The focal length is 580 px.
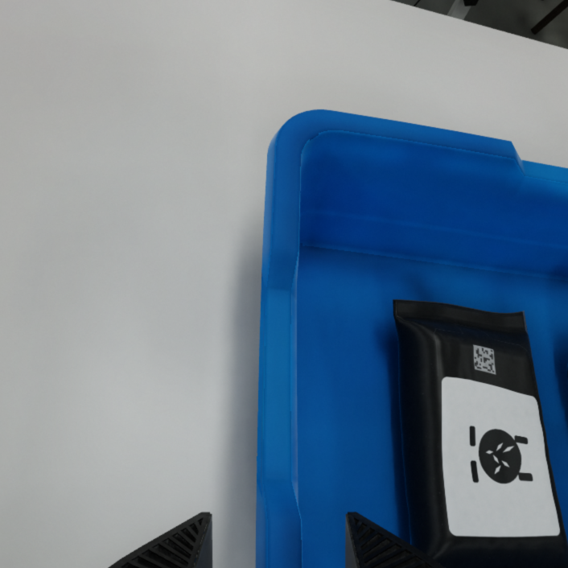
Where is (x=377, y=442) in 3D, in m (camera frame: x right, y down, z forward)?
(0.044, 0.074, 0.270)

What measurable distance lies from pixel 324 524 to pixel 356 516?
90 mm

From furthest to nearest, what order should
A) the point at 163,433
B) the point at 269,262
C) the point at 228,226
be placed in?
the point at 228,226 > the point at 163,433 > the point at 269,262

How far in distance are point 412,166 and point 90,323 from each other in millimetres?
164

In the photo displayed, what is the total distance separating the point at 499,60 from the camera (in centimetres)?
41.8

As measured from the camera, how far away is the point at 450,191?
0.28 meters

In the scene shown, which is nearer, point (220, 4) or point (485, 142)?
point (485, 142)

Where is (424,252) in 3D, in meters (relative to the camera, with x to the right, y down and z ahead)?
(0.077, -0.017, 0.315)

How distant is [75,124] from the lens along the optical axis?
30.6 cm

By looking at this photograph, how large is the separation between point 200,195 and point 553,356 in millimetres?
212

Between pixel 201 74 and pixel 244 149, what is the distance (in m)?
0.06

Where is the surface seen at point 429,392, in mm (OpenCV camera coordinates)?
(64, 48, 254)

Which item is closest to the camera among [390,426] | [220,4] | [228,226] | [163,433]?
[163,433]

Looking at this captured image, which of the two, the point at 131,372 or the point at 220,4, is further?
the point at 220,4

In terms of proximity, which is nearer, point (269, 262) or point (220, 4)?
point (269, 262)

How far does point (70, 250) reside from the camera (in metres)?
0.28

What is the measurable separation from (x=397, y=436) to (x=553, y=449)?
0.09 meters

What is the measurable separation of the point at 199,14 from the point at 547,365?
29.6cm

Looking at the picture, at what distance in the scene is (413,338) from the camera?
0.870 ft

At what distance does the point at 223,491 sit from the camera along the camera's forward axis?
0.810ft

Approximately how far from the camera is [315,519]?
0.25 meters

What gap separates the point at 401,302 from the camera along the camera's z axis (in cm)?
27.5

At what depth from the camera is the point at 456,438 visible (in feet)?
0.81
